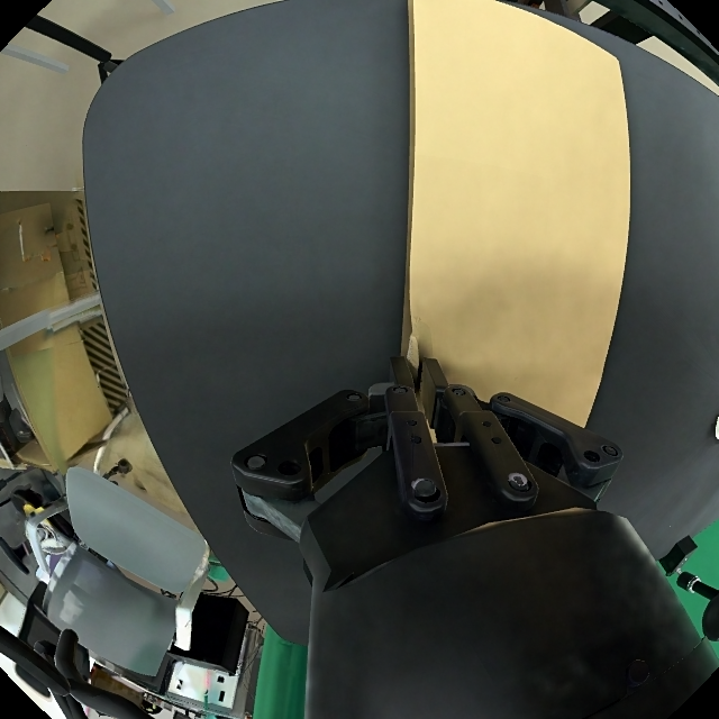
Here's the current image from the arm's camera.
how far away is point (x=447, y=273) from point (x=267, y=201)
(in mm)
99
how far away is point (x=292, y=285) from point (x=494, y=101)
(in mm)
145
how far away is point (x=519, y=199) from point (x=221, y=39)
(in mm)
191
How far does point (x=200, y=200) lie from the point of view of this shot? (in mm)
148
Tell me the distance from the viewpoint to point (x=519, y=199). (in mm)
135
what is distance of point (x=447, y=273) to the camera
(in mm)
151
